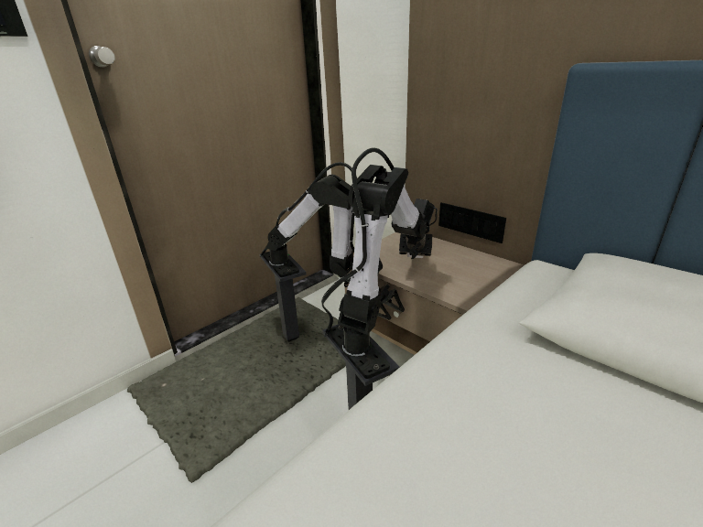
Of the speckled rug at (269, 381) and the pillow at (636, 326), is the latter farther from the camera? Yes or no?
no
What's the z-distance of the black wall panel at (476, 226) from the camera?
140.7 centimetres
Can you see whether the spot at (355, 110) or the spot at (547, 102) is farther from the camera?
the spot at (355, 110)
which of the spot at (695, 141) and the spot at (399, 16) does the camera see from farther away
the spot at (399, 16)
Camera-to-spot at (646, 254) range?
102.6 centimetres
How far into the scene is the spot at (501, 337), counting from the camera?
86.8 centimetres
